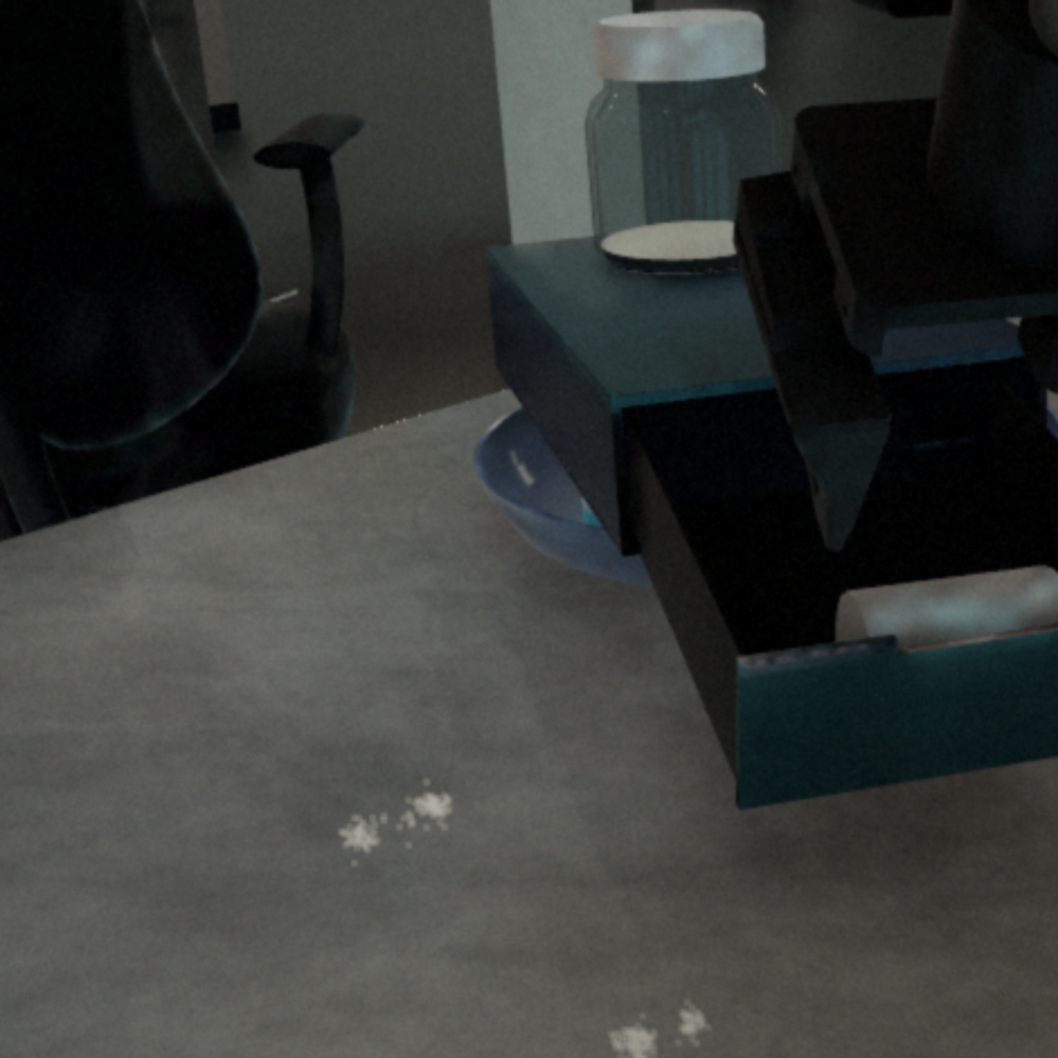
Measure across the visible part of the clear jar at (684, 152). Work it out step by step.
Physical span ≈ 7.5 cm
Edges: (681, 81), (690, 274)
Span in pixels = √((690 - 681)² + (274 - 81)²) = 193 px
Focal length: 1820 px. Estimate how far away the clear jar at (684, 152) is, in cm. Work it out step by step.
Distance from the camera = focal length × physical span / span in pixels = 1820 × 7.5 / 193 = 70.7 cm
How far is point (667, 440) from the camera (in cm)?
69.9
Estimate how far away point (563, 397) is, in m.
0.66
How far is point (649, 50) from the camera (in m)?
0.70
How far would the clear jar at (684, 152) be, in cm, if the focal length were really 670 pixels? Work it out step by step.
Distance from the camera = focal length × physical span / span in pixels = 670 × 7.5 / 193 = 26.0 cm
